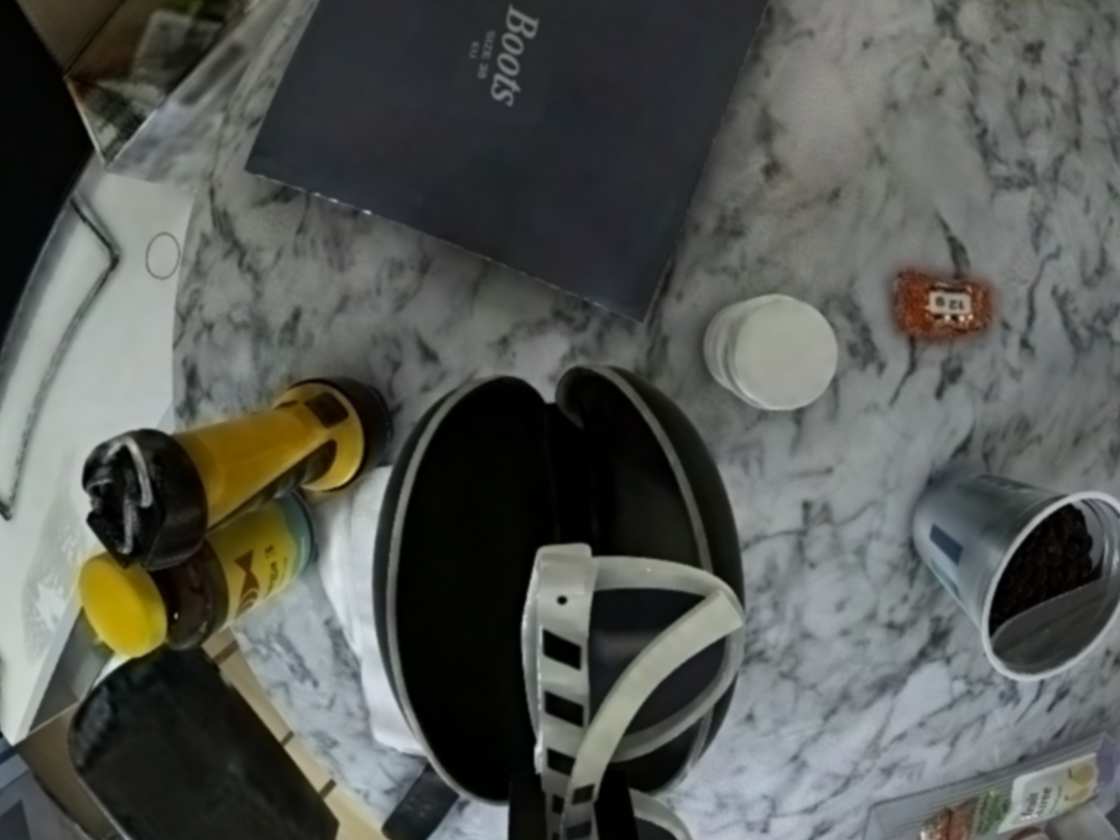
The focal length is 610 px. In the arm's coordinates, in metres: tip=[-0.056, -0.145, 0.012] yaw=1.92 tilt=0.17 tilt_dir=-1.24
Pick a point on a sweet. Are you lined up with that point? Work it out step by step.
Sweet: at (915, 313)
Going straight down, the gripper lands at: (603, 595)
Gap right in the picture: about 0.178 m
Gap up in the picture: about 0.110 m
Picture right, in the arm's axes = (cos(yaw), sin(yaw)) = (cos(1.92), sin(1.92)) = (-0.342, 0.940)
Picture up, in the arm's axes = (-sin(yaw), cos(yaw)) = (-0.940, -0.342)
Move = gap right * picture right + gap up * picture up = 0.178 * (-0.342, 0.940) + 0.110 * (-0.940, -0.342) = (-0.164, 0.130) m
Goal = tip + move = (-0.056, -0.145) + (-0.164, 0.130) = (-0.220, -0.015) m
Distance to move = sqrt((-0.164)^2 + 0.130^2) = 0.209 m
Lined up (within 0.02 m)? 0.209 >= 0.02, so no
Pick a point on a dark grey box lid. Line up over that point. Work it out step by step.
Dark grey box lid: at (494, 5)
Going straight down, the gripper lands at: (603, 595)
Gap right in the picture: about -0.070 m
Gap up in the picture: about 0.291 m
Picture right, in the arm's axes = (cos(yaw), sin(yaw)) = (cos(1.92), sin(1.92)) = (-0.342, 0.940)
Picture up, in the arm's axes = (-sin(yaw), cos(yaw)) = (-0.940, -0.342)
Move = gap right * picture right + gap up * picture up = -0.070 * (-0.342, 0.940) + 0.291 * (-0.940, -0.342) = (-0.250, -0.165) m
Goal = tip + move = (-0.056, -0.145) + (-0.250, -0.165) = (-0.306, -0.310) m
Distance to move = sqrt((-0.250)^2 + (-0.165)^2) = 0.300 m
Already lined up (within 0.02 m)? 0.300 >= 0.02, so no
